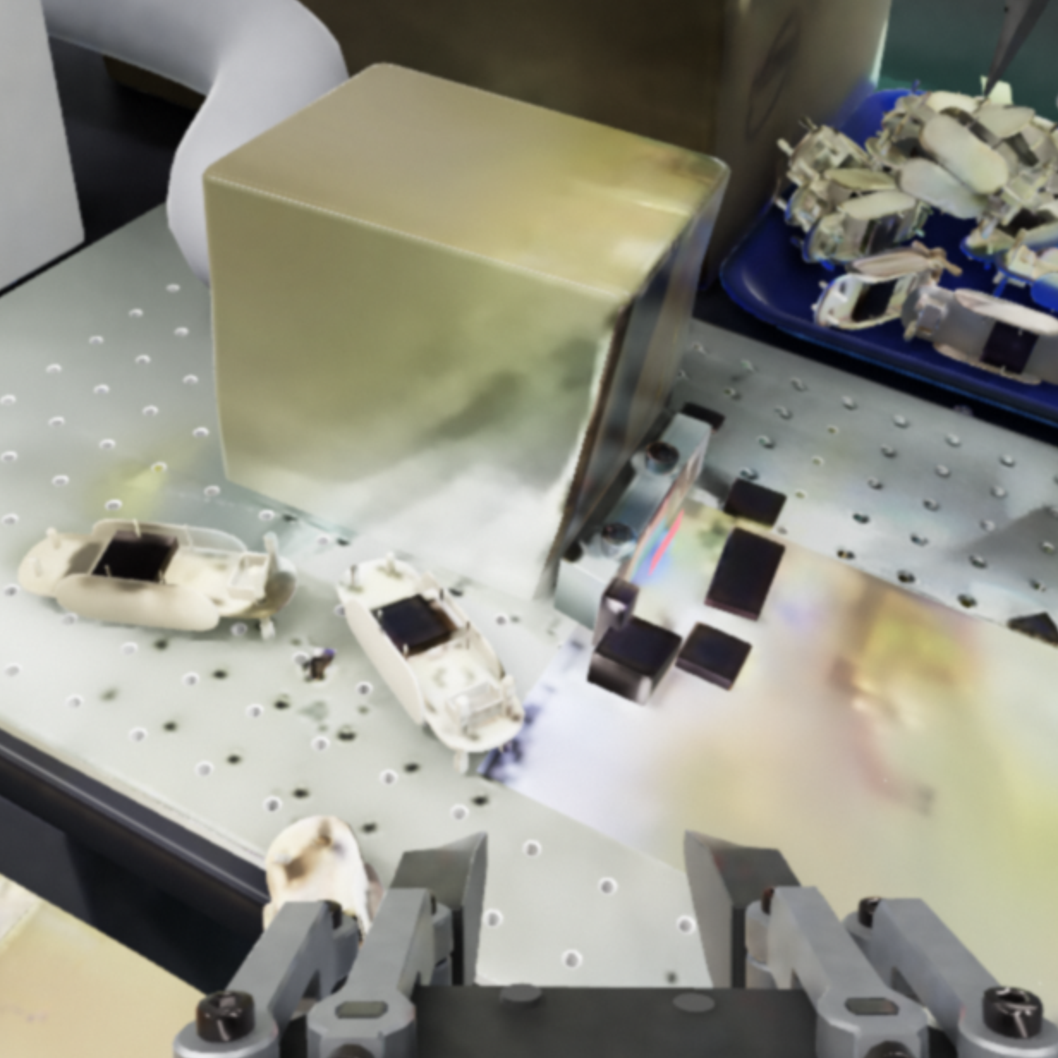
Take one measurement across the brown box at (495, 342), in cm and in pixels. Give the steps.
True size ~ 17.2 cm
Endpoints: (208, 259), (672, 393)
Size in pixels = sqrt((672 - 208)**2 + (393 - 259)**2) = 483 px
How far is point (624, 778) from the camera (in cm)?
36.2
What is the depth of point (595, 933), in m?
0.324
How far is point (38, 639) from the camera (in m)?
0.375
